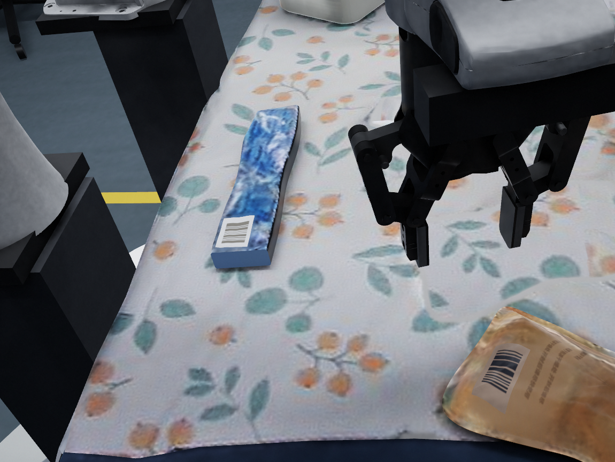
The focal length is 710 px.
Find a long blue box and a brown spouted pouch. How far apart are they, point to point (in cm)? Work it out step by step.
Long blue box: at (278, 142), depth ≈ 71.4 cm
Brown spouted pouch: at (588, 411), depth ≈ 44.5 cm
Offset across the image ≈ 29.5 cm
Depth offset = 71.4 - 44.5 = 26.9 cm
Distance = √(offset across the image² + depth offset²) = √(29.5² + 26.9²) = 39.9 cm
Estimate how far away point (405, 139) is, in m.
0.392
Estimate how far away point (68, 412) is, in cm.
81.6
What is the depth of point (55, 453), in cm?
88.6
